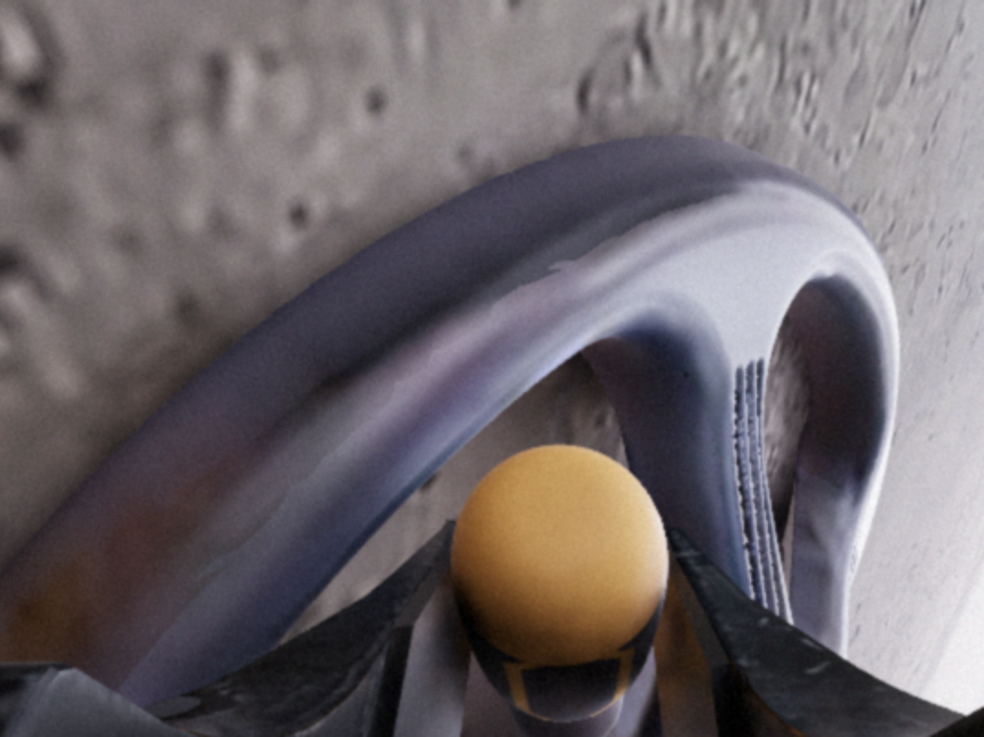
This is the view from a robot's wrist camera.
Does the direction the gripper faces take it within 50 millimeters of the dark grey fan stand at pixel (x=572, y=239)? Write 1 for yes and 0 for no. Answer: 1
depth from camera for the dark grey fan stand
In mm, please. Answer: 152 millimeters.
